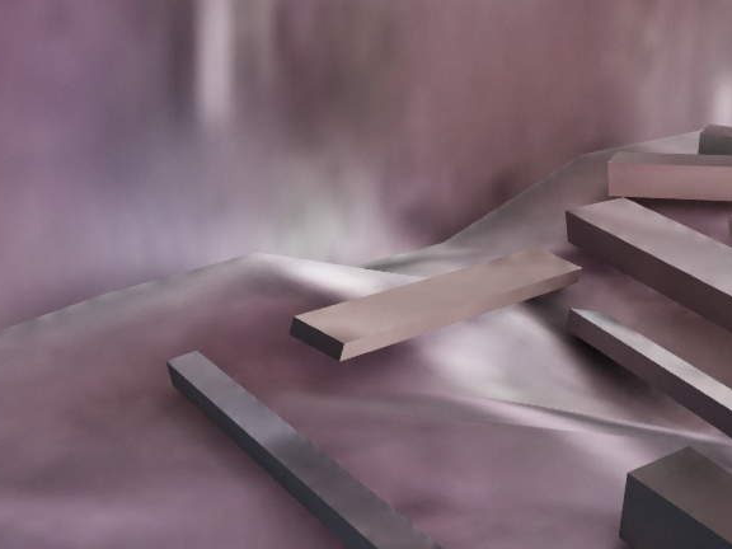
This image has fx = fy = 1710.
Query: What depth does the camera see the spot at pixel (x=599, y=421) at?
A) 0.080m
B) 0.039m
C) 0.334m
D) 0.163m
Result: C) 0.334m
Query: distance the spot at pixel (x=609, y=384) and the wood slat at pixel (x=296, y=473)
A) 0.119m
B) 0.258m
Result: A) 0.119m
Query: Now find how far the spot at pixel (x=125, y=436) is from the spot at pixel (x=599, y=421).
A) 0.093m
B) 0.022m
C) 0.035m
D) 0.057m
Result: A) 0.093m
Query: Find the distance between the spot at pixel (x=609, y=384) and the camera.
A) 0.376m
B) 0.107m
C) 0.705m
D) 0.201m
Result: A) 0.376m
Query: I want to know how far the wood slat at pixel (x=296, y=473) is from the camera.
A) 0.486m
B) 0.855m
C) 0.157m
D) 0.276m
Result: D) 0.276m
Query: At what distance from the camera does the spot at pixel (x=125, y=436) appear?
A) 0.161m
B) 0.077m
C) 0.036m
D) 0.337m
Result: D) 0.337m
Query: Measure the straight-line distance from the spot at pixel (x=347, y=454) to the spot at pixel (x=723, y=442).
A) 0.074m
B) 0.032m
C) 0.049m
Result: A) 0.074m
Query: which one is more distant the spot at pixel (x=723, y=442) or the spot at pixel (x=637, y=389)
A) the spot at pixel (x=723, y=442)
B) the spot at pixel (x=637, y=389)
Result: B) the spot at pixel (x=637, y=389)
